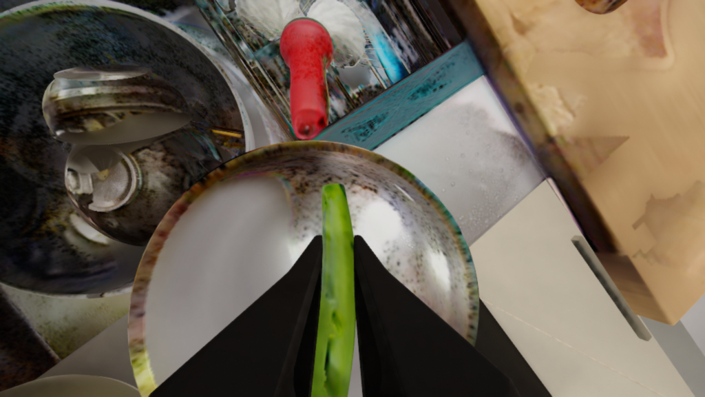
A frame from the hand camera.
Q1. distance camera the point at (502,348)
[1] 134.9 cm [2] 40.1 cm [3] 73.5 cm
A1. 3

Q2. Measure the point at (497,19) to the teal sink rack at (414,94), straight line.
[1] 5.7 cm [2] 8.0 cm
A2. 2

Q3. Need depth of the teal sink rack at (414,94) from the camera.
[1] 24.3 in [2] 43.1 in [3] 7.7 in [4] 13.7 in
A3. 3

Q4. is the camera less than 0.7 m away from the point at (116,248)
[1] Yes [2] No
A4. 1

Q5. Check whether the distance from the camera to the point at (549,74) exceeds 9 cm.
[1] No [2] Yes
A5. 2

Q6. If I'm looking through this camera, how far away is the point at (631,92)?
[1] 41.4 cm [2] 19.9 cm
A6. 2

